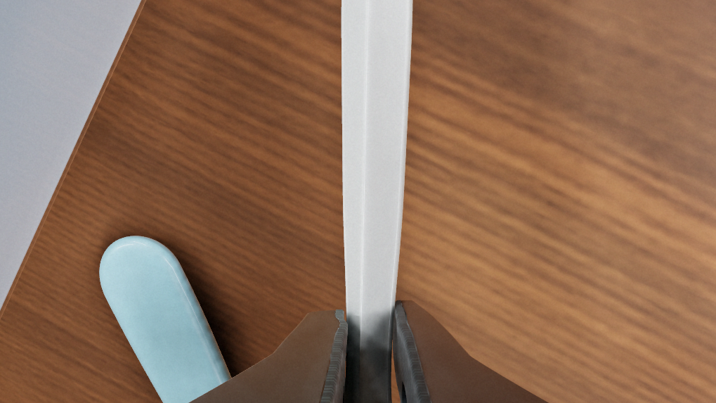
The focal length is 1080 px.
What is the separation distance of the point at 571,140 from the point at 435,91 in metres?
0.029

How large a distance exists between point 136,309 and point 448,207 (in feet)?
0.253

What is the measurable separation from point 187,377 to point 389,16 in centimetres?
11.9

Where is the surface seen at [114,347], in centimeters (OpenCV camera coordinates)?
(-5.9, 3.5, 26.4)

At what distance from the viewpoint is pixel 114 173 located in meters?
0.248

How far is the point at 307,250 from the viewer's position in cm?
23.8

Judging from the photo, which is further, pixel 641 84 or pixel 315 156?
pixel 315 156

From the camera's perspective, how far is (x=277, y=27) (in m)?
0.224

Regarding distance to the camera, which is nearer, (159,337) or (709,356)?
(709,356)

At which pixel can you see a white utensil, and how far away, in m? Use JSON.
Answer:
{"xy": [378, 101], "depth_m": 0.163}

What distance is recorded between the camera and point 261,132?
0.764 feet

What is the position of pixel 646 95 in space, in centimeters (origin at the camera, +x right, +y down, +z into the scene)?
(5.4, -2.0, 20.4)

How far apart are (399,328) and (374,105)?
0.033m

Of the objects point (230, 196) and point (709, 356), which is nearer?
point (709, 356)

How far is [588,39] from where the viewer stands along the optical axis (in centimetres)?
20.4

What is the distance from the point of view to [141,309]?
0.247 meters

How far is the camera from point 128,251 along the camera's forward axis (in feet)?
0.802

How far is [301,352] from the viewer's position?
14.4cm
